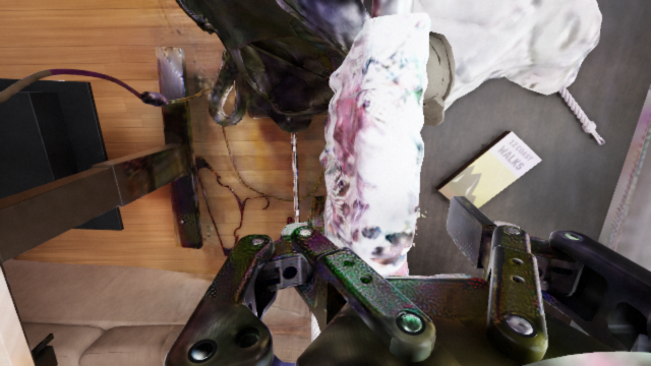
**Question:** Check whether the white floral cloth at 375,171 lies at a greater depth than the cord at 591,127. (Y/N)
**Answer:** N

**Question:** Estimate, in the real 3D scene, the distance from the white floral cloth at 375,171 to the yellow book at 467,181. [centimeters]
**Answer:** 49.3

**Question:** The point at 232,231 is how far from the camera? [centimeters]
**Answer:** 113.3

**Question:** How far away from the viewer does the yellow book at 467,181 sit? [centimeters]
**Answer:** 58.4

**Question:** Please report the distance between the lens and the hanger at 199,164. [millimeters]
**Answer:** 1051

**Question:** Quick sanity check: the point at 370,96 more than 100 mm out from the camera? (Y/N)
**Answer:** Y

